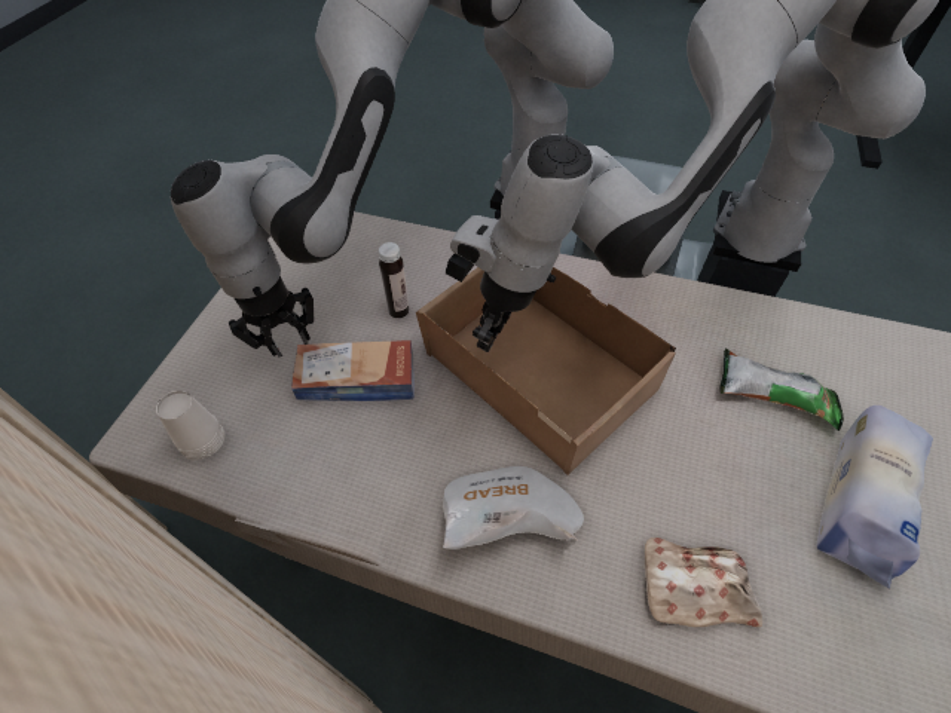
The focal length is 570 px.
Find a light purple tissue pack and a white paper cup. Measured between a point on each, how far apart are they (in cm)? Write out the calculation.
Light purple tissue pack: pixel (870, 477), depth: about 79.0 cm
White paper cup: pixel (192, 437), depth: about 88.3 cm
Difference across the image: about 98.9 cm
Depth difference = 88.3 - 79.0 = 9.3 cm
Total distance = sqrt(difference across the image^2 + depth difference^2) = sqrt(98.9^2 + 9.3^2) = 99.3 cm
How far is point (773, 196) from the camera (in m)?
1.085
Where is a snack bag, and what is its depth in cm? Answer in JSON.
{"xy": [809, 398], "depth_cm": 94.3}
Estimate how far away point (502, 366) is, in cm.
103.5
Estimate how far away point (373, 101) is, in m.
0.696
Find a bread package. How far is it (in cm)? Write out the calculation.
Location: (541, 505)
Edges: (444, 510), (574, 501)
Size in the image = sqrt((574 - 444)^2 + (510 - 501)^2) = 130 px
True size: about 20.3 cm
Depth = focal length * true size / size in the image = 570 * 20.3 / 130 = 89.0 cm
